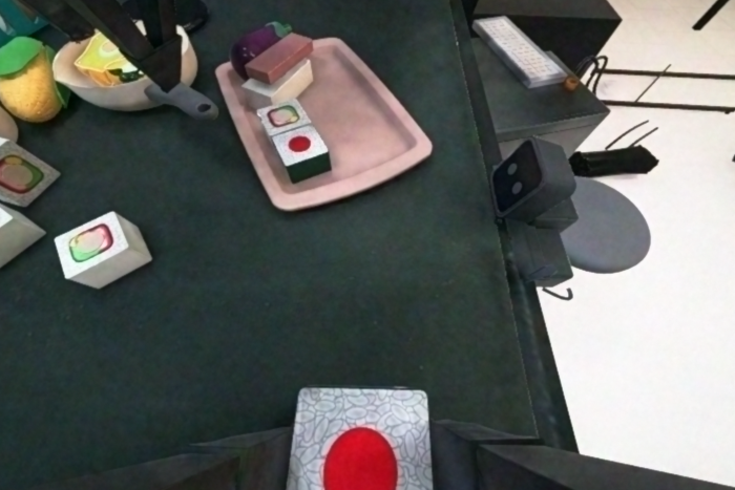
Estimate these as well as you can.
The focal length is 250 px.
Distance between end-effector fingertips and the block located at (309, 147)? A rough figure will do.
20 cm.
Test item: indicate whether the small white block located at (20, 184) is located left or right of the gripper.
Left.
What's the forward offset of the small white block located at (20, 184) from the fingertips along the tool axis? A rough figure will do.
12 cm.
In the wrist cam, what up/down offset separates the end effector's pointing axis from the small white block located at (20, 184)? A rough figure will do.
Up 12 cm.
